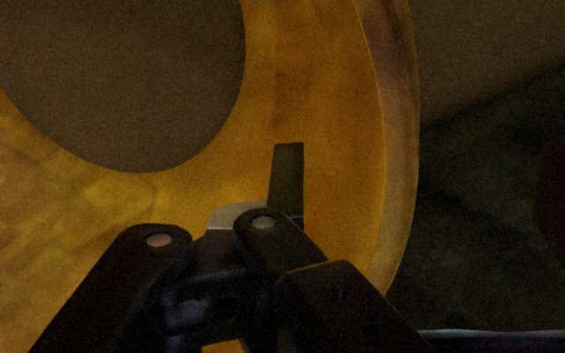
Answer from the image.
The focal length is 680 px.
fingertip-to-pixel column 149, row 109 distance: 174 millimeters.
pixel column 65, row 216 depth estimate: 331 millimeters.
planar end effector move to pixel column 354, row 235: Left: 10 millimeters, down: 43 millimeters.
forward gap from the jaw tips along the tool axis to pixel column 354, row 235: 38 millimeters.
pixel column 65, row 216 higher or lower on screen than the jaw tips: Lower.
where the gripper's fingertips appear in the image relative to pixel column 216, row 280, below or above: Above.
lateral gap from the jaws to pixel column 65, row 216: Left: 142 millimeters.
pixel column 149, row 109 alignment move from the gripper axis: Left: 98 millimeters, down: 37 millimeters.
